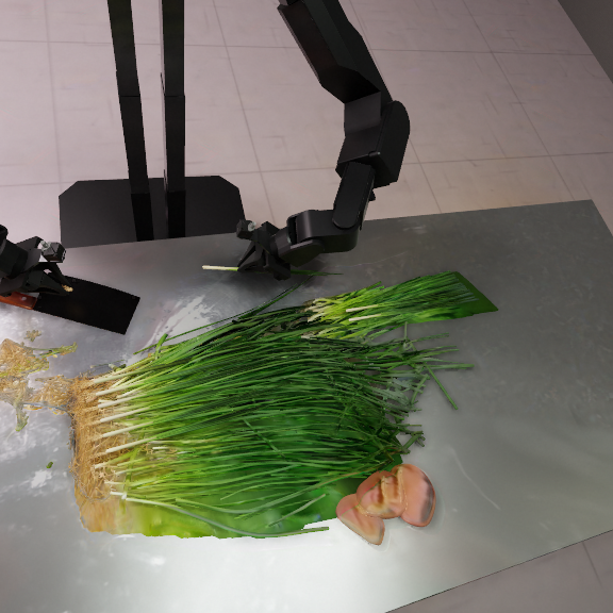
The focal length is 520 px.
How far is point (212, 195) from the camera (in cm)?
187.3
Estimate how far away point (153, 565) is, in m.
0.84
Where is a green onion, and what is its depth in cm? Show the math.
Pixel: (206, 393)
Edge pixels: (100, 422), (236, 385)
Size in the image = √((236 - 100)² + (422 - 385)²) = 141 px
True size ≈ 22.0 cm
Depth = focal length × true size / size in the image = 520 × 22.0 / 141 = 81.1 cm
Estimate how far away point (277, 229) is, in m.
1.00
